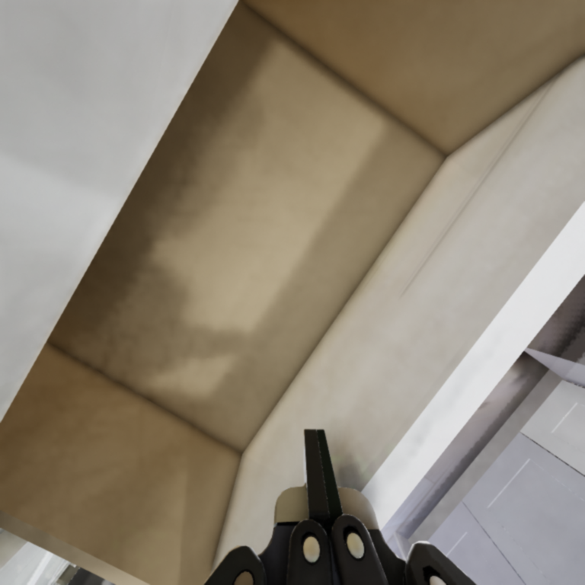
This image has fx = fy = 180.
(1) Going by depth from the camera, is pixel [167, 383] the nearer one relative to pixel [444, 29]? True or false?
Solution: false
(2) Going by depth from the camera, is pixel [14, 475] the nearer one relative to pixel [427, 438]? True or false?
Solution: false
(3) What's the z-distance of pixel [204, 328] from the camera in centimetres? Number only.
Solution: 21.5
